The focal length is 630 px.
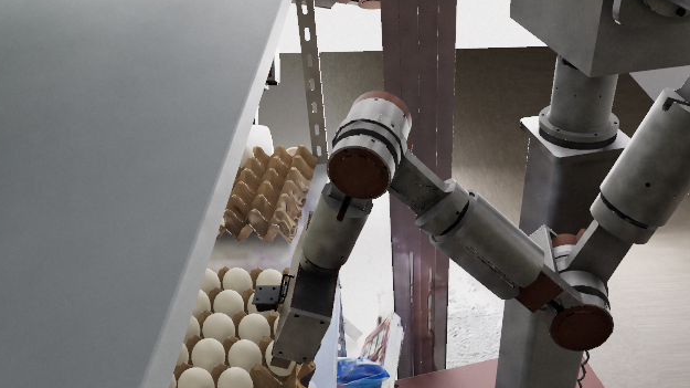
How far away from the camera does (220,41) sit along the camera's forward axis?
0.688 meters

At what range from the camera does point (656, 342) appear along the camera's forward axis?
217.6cm

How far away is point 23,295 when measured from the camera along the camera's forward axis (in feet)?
1.168

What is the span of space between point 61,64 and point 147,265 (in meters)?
0.362

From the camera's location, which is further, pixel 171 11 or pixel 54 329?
pixel 171 11

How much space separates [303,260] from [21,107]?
28.7cm

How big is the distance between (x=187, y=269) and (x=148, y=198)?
0.085 meters

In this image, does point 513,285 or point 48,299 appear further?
point 513,285

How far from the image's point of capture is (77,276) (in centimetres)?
36.7

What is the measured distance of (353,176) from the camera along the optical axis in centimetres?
59.4

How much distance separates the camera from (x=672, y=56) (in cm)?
86.4

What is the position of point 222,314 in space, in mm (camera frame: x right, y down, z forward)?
(-165, 165, 868)

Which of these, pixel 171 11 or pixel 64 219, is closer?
pixel 64 219

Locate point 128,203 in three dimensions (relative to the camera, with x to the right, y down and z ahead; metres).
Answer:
(-0.140, 0.008, 0.428)

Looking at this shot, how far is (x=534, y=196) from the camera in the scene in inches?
44.53

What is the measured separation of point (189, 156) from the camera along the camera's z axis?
1.571ft

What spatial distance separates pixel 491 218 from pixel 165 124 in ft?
1.052

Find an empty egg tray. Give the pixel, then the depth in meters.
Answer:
[256, 187], 1.306 meters
